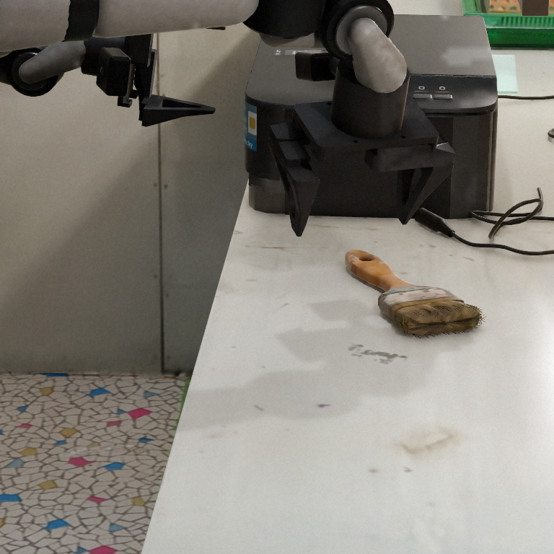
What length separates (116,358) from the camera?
3370 mm

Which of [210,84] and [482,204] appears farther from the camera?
[210,84]

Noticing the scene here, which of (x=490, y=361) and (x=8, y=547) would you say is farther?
(x=8, y=547)

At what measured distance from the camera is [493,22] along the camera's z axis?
2.59 meters

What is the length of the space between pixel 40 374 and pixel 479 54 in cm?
155.9

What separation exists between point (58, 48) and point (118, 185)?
3.846 ft

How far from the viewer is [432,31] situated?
6.954 feet

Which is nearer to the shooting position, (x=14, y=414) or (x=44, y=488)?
(x=44, y=488)

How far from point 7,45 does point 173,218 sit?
6.293ft

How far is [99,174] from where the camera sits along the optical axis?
326.6 centimetres

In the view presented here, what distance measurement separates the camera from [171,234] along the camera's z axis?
10.797 ft

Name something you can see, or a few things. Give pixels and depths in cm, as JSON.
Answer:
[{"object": "orange handled paint brush", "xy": [401, 305], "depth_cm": 161.4}, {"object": "black cable", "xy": [431, 218], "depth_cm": 185.7}]

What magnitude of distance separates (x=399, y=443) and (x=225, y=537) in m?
0.19

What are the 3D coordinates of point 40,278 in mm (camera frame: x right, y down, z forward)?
(-398, 2, 3332)

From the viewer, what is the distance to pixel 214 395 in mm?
1474

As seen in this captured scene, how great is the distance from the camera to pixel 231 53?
318.5 cm

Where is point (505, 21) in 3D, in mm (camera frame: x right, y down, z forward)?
(299, -335, 2586)

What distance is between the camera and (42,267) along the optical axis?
3326 millimetres
